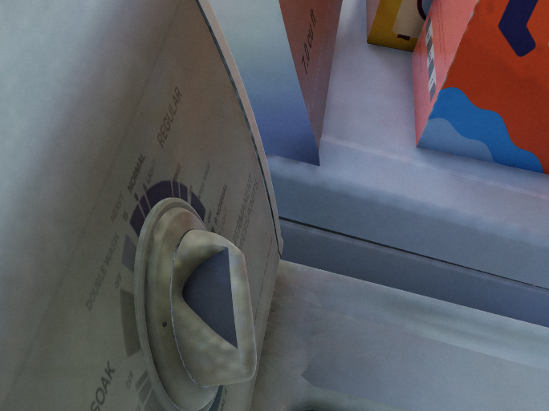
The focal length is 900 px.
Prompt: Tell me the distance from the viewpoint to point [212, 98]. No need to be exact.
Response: 0.35 metres

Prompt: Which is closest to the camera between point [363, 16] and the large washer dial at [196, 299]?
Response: the large washer dial at [196, 299]

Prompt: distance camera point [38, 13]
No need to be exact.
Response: 0.27 metres

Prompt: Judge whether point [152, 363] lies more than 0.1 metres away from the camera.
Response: yes

